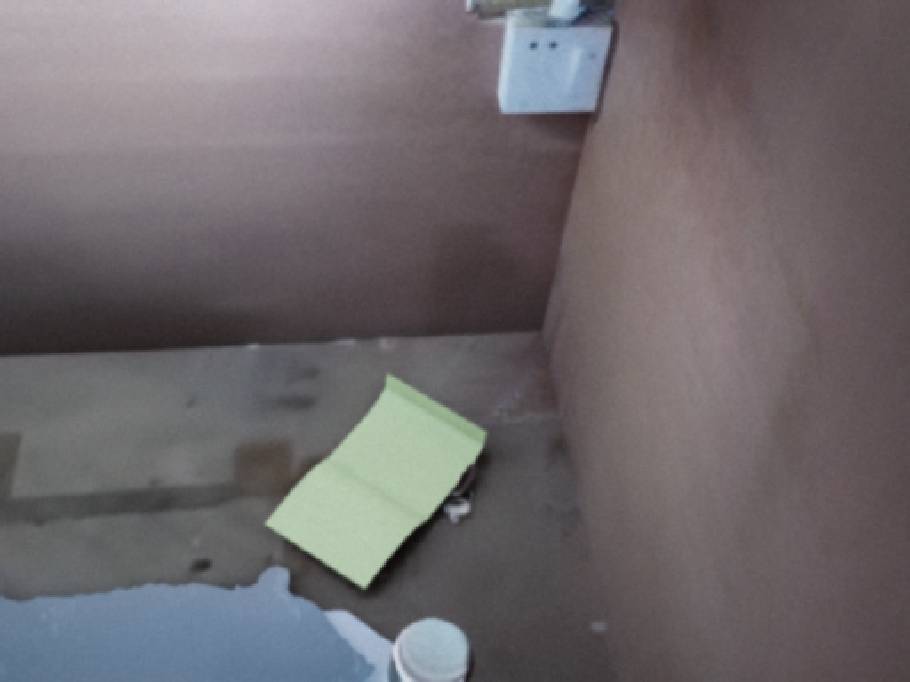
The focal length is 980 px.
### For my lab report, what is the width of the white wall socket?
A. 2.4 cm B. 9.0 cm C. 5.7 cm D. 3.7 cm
B

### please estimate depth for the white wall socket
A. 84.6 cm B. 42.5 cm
A

